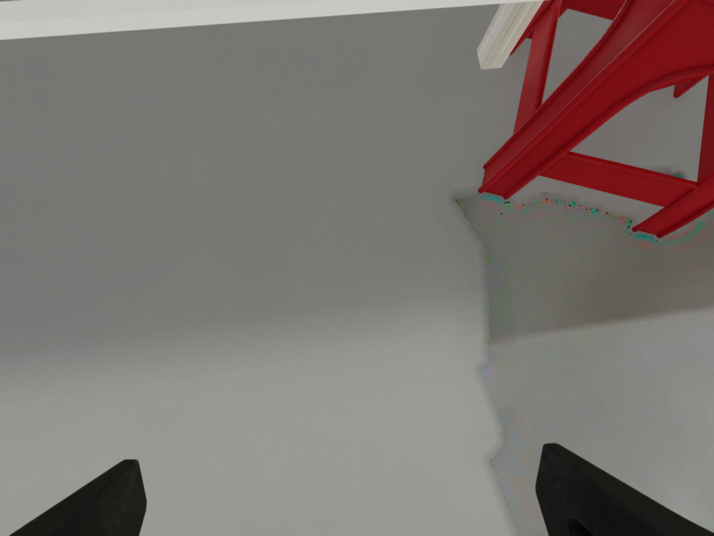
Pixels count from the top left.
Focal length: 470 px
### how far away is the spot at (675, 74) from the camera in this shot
19.1 in

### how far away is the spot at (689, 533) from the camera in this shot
2.7 in

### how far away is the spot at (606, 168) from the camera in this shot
26.2 in

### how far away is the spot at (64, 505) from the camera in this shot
3.2 in

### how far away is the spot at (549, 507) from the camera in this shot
4.0 in

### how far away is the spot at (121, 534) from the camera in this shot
3.7 in

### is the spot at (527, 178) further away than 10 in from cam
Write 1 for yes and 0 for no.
1

